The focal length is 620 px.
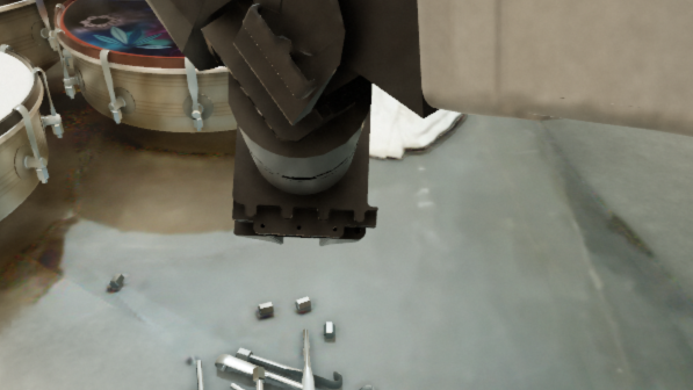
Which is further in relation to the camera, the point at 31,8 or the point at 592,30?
the point at 31,8

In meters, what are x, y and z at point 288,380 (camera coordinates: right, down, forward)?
(-0.050, 0.160, 0.541)

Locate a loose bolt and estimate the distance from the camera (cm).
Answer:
(242,355), 56.8 cm

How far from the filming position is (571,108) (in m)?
0.16

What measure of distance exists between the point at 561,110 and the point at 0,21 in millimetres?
851

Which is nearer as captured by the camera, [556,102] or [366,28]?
[556,102]

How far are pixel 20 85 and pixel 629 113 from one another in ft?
2.15

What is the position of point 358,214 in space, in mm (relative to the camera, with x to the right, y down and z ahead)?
(6, 11, 343)

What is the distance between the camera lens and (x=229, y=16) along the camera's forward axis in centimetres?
24.2

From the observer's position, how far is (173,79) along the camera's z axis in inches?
28.80

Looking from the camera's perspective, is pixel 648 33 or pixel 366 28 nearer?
pixel 648 33

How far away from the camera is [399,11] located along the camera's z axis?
169mm

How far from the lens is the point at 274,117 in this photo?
23.9 cm

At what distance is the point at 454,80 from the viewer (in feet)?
0.55

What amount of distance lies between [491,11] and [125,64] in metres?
0.65

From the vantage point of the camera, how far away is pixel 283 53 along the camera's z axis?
7.55 inches

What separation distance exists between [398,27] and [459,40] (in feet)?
0.06

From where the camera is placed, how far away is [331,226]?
1.137 ft
